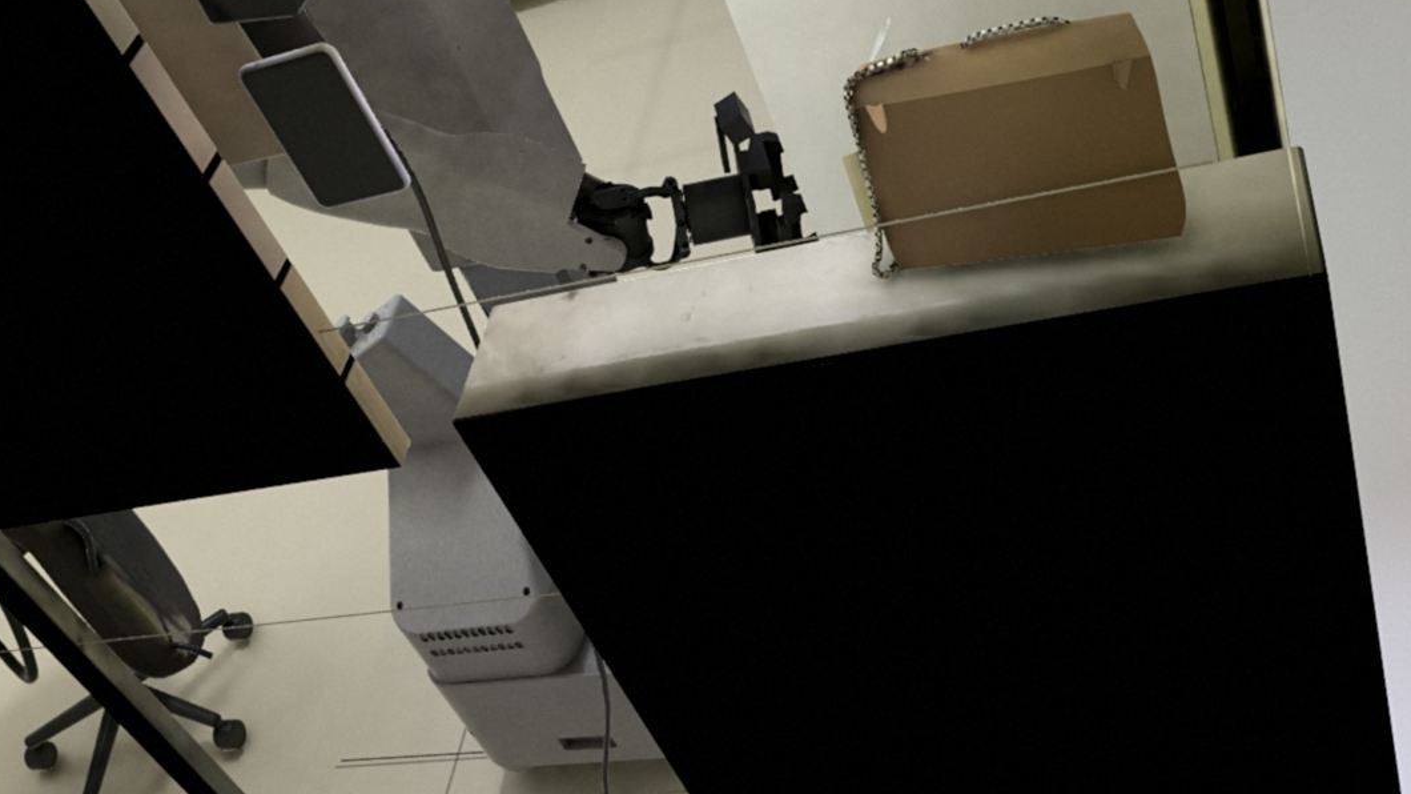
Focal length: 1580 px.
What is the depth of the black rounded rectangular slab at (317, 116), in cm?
114.7
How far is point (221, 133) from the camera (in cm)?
119.1
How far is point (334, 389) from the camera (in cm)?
126.3
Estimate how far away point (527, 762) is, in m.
2.124
